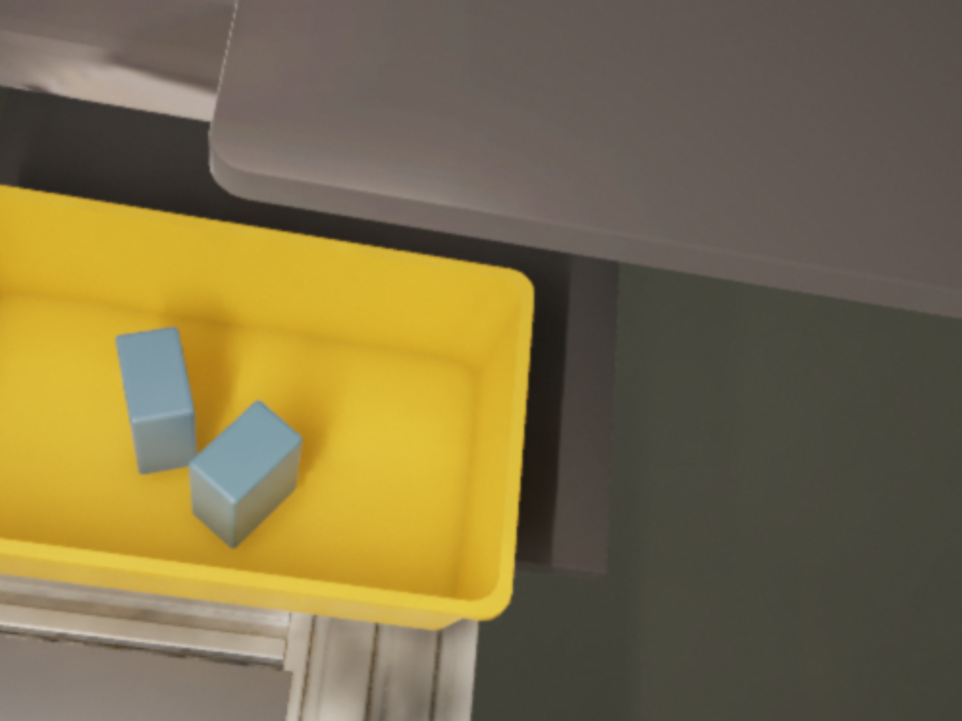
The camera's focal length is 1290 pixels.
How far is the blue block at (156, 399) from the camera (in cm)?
54.4
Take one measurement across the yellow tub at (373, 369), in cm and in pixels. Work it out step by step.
Actual size ≈ 17.1 cm
Opposite edges: (173, 595), (234, 223)
Size in pixels = √((234 − 173)² + (595 − 223)²) = 377 px
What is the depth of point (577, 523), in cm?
64.5
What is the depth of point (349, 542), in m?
0.618
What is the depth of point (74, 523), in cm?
59.9
